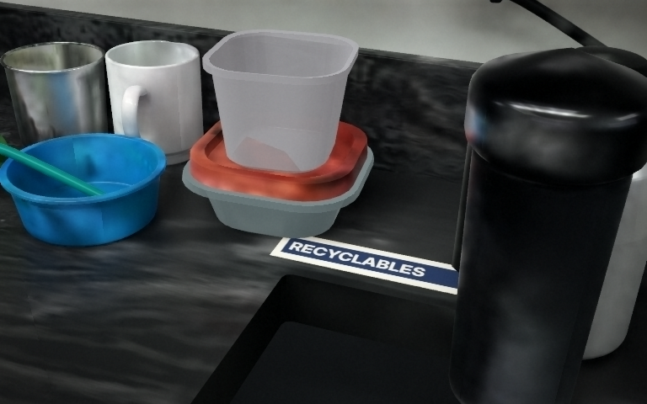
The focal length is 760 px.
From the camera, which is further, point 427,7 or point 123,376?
point 427,7

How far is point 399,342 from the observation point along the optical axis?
0.516 metres

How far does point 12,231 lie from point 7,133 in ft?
0.643

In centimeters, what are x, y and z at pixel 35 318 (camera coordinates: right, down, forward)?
(-17.8, 7.2, 46.8)

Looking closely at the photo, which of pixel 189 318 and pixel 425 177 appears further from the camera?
pixel 425 177

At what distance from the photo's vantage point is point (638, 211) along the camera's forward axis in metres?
0.404

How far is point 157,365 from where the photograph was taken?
1.420ft

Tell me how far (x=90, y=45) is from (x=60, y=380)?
0.385m

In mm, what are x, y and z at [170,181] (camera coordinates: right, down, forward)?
(-130, -17, 640)

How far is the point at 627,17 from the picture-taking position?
564 millimetres

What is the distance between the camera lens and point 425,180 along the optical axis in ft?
2.153

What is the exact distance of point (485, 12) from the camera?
0.596 m

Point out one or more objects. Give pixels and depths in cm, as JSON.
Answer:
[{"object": "green scrub brush", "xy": [5, 153], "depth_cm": 56.5}, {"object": "red lidded food tub", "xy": [350, 156], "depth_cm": 55.8}, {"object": "black cylinder", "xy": [532, 169], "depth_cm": 31.7}, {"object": "translucent plastic tub", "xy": [276, 70], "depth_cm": 60.0}]

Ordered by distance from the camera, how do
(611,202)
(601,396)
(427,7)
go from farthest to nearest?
(427,7) > (601,396) > (611,202)

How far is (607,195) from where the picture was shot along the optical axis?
32.9 centimetres

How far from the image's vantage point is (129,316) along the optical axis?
473mm

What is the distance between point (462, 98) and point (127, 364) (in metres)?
0.340
